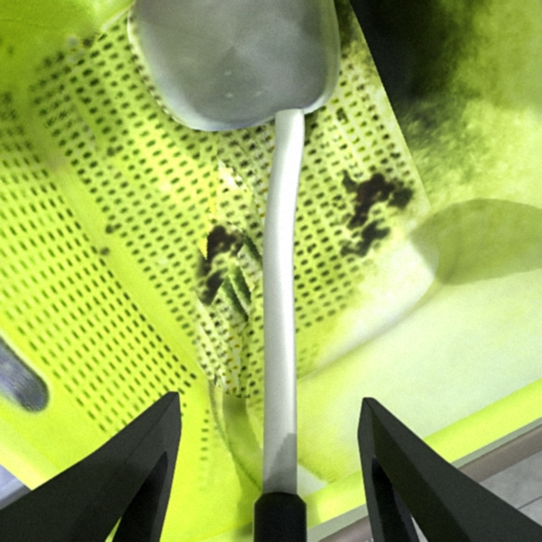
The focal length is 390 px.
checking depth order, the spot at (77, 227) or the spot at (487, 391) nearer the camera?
The spot at (487, 391)
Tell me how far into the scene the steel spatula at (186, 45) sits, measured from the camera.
19.8cm
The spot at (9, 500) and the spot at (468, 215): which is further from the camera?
The spot at (9, 500)
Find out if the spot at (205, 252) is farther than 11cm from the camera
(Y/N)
Y
